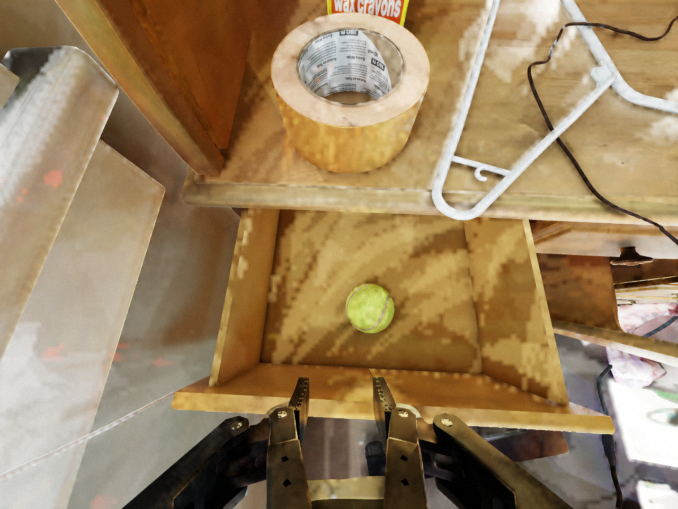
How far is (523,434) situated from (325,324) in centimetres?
80.8

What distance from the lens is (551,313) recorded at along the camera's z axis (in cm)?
48.5

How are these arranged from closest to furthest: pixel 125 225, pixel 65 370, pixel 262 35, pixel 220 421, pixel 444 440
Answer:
pixel 444 440 → pixel 65 370 → pixel 125 225 → pixel 262 35 → pixel 220 421

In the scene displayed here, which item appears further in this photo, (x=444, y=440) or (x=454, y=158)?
(x=454, y=158)

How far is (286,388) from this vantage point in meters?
0.196

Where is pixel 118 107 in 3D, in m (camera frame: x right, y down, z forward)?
(-0.172, -0.114, 0.168)

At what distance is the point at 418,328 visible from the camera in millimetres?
306

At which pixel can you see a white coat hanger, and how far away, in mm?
(601,76), 212 mm

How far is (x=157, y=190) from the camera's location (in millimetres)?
194

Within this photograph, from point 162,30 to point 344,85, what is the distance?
141mm

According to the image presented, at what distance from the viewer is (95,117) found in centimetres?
12.0

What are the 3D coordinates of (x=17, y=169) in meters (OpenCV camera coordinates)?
(-0.138, -0.036, 0.093)

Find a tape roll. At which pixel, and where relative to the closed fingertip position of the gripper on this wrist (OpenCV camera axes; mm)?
(313,59), offset (-23, -253, 29)

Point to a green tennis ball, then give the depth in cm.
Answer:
(365, 311), 25.5 cm

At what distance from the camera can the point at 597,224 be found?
223 millimetres

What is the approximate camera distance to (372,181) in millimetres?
187

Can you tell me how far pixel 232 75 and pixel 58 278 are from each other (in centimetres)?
20.8

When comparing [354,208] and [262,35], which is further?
[262,35]

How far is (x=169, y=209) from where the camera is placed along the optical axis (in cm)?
22.2

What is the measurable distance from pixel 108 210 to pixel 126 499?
249mm
